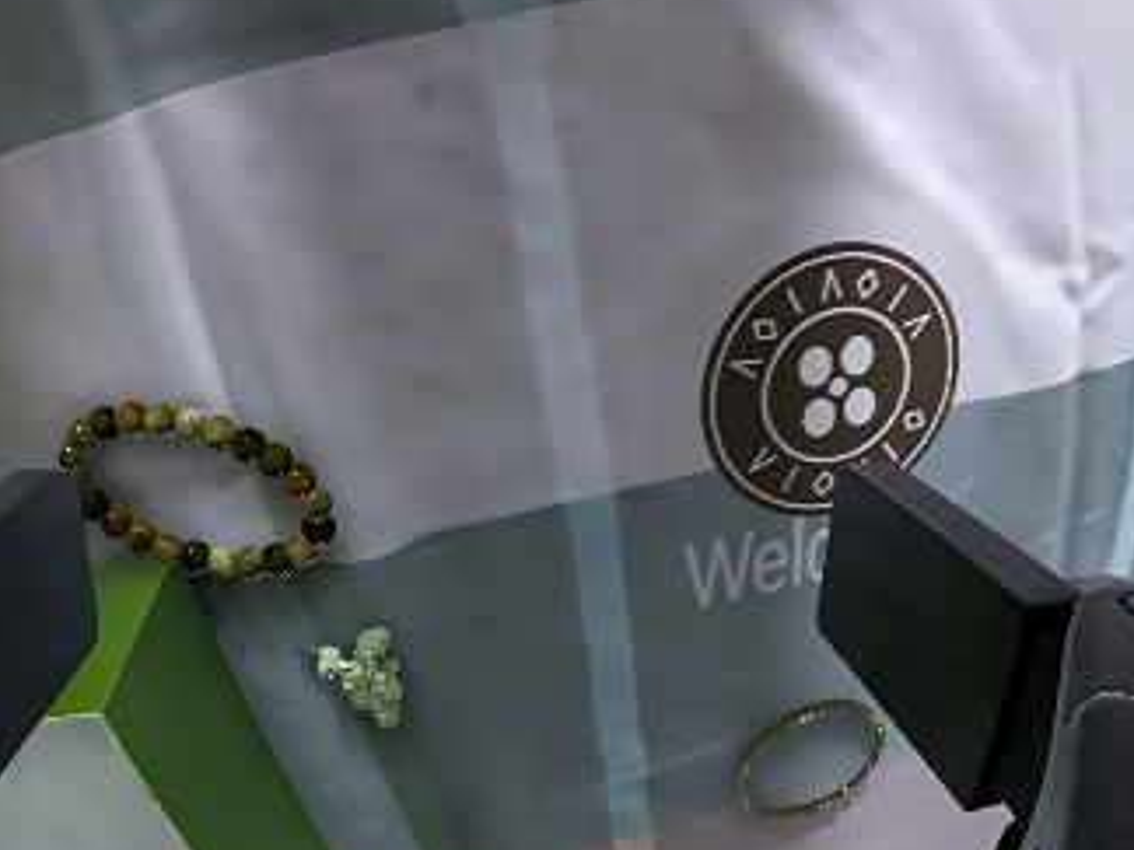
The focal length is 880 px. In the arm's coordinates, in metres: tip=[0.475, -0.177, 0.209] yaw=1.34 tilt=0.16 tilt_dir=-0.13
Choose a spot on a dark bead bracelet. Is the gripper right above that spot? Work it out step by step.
Dark bead bracelet: pixel (260, 449)
Spot straight below the gripper: (441, 278)
Error right in the image ≈ -0.048 m
Error up in the image ≈ -0.044 m
Image right, in the arm's axes = (cos(yaw), sin(yaw)) = (cos(1.34), sin(1.34)) = (0.229, 0.973)
Image up, in the arm's axes = (-sin(yaw), cos(yaw)) = (-0.973, 0.229)
Move = error right * image right + error up * image up = -0.048 * (0.229, 0.973) + (-0.044) * (-0.973, 0.229) = (0.032, -0.057) m
New position = tip + move = (0.475, -0.177) + (0.032, -0.057) = (0.507, -0.234) m
Distance to move = sqrt(0.032^2 + (-0.057)^2) = 0.065 m
Lined up (within 0.02 m)? 0.065 >= 0.02, so no
